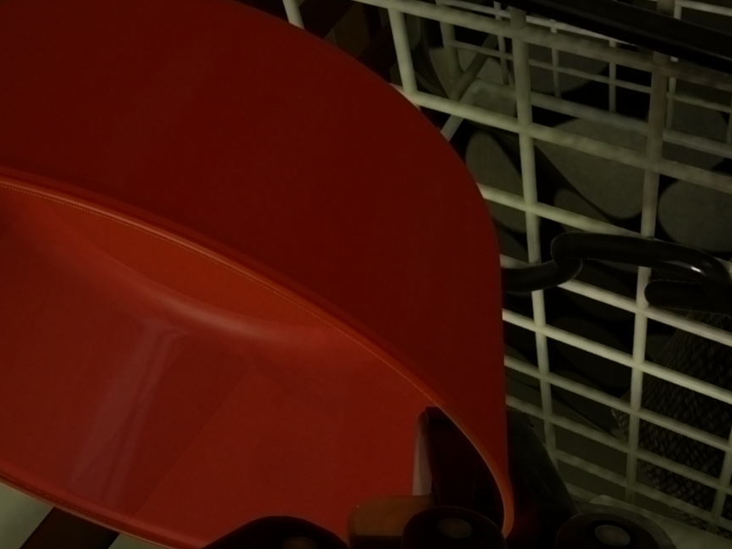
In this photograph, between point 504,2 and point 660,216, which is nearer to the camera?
point 504,2

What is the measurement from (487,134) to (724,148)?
1.610 ft

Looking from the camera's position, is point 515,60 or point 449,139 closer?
point 515,60

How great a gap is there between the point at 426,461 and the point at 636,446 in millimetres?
175

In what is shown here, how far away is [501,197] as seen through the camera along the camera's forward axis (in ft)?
0.79

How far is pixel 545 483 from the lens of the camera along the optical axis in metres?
0.14

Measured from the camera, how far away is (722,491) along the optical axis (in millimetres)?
308

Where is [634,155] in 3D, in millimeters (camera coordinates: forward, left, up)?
(209, -53, 23)

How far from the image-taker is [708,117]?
2.366 ft

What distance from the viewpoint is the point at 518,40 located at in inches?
7.78

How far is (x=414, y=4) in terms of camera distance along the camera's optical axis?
8.03 inches

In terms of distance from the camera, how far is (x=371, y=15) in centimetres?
93.3

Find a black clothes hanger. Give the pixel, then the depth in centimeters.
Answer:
(701,39), 17.0 centimeters

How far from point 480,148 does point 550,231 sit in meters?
0.10

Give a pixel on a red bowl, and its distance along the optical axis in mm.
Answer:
(110, 260), 212 mm

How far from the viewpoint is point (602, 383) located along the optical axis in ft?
3.68

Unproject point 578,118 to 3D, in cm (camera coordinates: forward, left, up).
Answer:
(76.3, -15.4, 11.3)

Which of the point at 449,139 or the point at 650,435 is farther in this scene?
the point at 650,435
